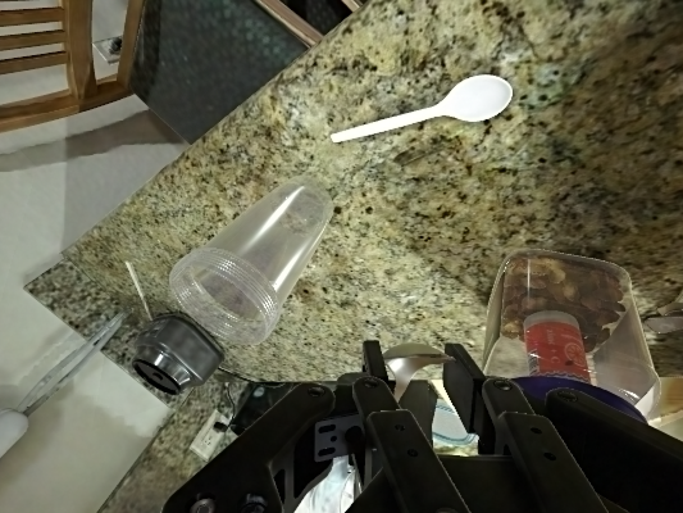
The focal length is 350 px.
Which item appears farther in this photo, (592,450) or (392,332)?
(392,332)

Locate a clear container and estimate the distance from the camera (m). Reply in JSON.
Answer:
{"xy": [263, 239], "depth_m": 0.317}

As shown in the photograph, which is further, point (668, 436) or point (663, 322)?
point (663, 322)

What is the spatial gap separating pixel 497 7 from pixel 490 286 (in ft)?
0.915

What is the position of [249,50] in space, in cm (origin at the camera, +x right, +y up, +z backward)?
(-18.2, 40.5, -69.8)

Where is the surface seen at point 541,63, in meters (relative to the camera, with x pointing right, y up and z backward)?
(0.152, 0.147, -0.271)

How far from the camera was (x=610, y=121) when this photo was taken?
27.8cm

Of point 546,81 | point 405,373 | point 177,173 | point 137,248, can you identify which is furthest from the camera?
point 137,248

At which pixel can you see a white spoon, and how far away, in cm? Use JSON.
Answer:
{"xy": [474, 99], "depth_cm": 30.1}

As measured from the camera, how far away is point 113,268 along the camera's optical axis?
77.4cm

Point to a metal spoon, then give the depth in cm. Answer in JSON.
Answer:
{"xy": [415, 355], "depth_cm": 13.1}

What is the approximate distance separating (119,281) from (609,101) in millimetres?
903

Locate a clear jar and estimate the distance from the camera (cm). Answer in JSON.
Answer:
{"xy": [526, 317], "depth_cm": 29.9}

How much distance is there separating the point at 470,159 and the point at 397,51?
0.116 m

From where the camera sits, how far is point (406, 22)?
0.940 feet

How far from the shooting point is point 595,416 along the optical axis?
0.104 metres

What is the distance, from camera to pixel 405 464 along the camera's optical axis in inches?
3.06

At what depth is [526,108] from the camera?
293 mm

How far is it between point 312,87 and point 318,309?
1.131ft

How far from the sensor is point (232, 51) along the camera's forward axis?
708 mm

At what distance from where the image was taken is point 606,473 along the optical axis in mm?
108
